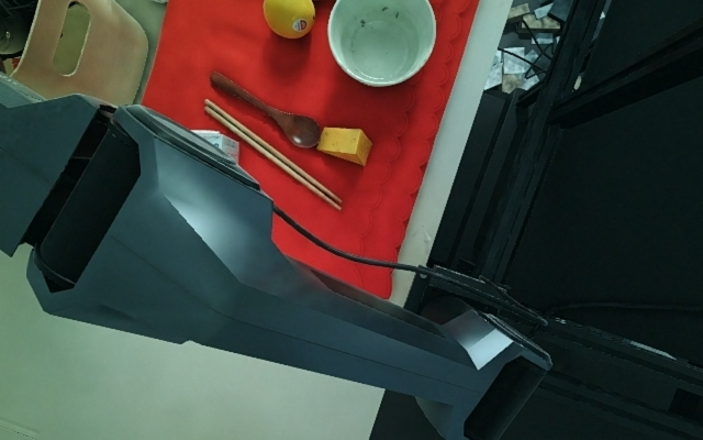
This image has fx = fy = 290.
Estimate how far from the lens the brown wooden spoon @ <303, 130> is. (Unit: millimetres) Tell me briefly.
Approximately 404 millimeters.
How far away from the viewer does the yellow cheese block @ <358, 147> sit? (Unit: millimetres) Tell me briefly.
Roughly 360 millimeters from the viewpoint.
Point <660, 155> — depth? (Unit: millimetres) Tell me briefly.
Close to 393 millimeters.
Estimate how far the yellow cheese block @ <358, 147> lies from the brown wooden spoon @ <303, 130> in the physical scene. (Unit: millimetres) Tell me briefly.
Around 93 millimeters.
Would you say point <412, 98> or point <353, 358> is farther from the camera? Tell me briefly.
I think point <412, 98>.
